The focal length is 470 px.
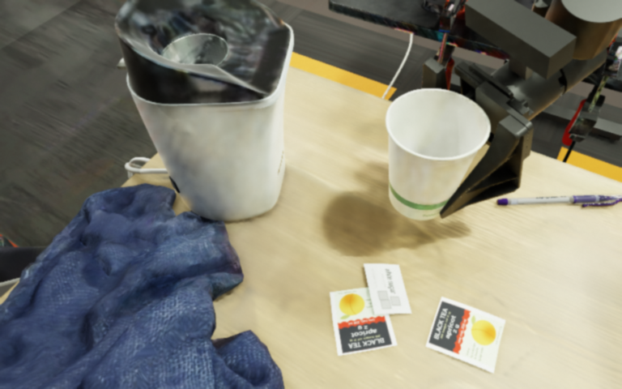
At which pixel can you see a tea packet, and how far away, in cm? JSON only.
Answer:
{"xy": [469, 340], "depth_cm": 44.9}

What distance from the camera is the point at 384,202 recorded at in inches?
22.00

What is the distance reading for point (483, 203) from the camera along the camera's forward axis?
552 mm

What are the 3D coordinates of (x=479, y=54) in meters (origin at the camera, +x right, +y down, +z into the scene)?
(0.691, -0.572, 1.920)

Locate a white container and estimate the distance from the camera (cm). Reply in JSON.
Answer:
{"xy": [191, 74], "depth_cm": 37.8}

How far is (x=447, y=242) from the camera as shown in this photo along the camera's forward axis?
1.708 ft

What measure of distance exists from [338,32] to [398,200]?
5.726 ft

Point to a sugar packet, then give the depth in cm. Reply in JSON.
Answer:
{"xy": [388, 297], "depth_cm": 47.7}

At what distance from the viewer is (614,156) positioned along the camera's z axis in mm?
1561

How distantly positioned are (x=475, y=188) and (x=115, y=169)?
142.2cm

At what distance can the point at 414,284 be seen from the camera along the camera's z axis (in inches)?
19.34

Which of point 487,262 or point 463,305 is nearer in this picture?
point 463,305

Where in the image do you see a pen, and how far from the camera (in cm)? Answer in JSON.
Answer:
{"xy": [560, 201], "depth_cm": 54.0}

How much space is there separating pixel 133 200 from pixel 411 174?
0.34m

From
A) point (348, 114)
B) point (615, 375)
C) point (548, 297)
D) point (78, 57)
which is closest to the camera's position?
point (615, 375)

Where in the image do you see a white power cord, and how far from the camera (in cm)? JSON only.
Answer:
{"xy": [131, 164], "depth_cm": 62.0}

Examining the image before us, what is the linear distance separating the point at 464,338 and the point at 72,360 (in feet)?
1.23

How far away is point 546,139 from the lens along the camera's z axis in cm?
161.7

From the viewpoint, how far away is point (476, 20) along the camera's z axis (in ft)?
1.29

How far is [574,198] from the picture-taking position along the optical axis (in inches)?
21.22

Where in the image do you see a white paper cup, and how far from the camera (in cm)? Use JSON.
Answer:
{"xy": [436, 156], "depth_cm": 48.5}

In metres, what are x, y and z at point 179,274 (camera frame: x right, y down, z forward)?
(-0.136, 0.082, 0.483)
